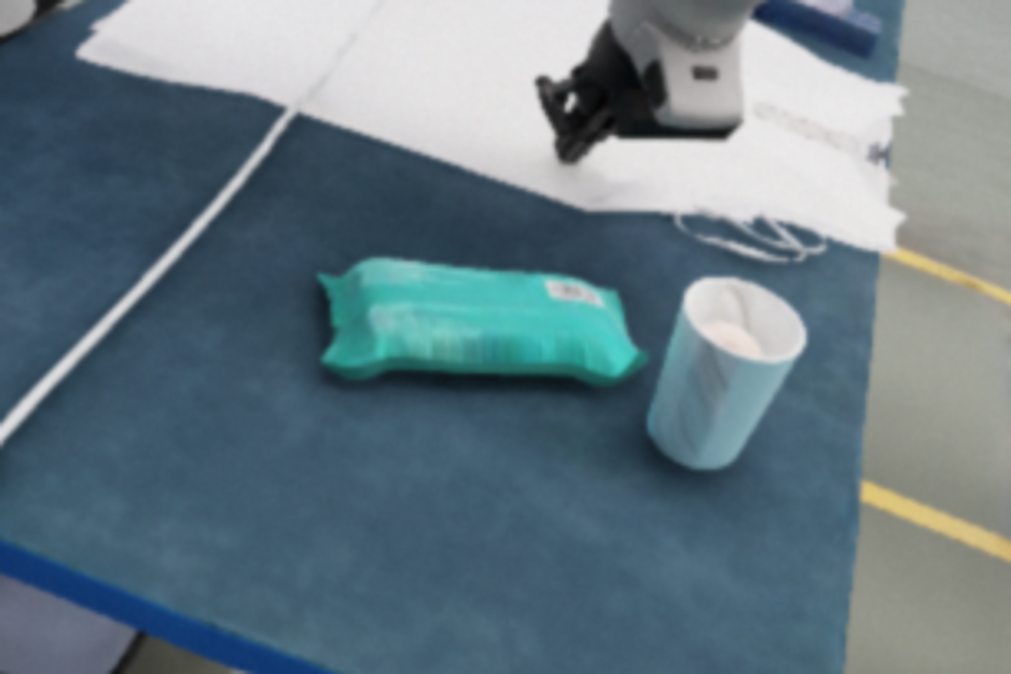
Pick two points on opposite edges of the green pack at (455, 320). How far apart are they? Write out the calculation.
Actual span ~ 18.7 cm
Edges: (334, 317), (624, 325)
Span in the image = sqrt((624 - 334)**2 + (325 - 317)**2) = 290 px
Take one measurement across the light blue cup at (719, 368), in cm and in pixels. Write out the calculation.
Actual span ~ 12.0 cm
Edges: (674, 460), (760, 288)
Span in the image = sqrt((760 - 674)**2 + (460 - 288)**2) = 192 px
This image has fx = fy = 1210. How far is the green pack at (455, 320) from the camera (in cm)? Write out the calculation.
Depth = focal length * actual span / span in the image = 1210 * 18.7 / 290 = 78.0 cm
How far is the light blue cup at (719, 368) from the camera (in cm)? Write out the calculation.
Depth = focal length * actual span / span in the image = 1210 * 12.0 / 192 = 75.6 cm
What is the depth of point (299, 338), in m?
0.74
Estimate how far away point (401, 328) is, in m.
0.73
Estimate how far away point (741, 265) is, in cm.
96.5
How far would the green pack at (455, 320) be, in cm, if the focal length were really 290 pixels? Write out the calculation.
Depth = focal length * actual span / span in the image = 290 * 18.7 / 290 = 18.7 cm
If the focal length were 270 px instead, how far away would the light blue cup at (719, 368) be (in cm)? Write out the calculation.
Depth = focal length * actual span / span in the image = 270 * 12.0 / 192 = 16.9 cm
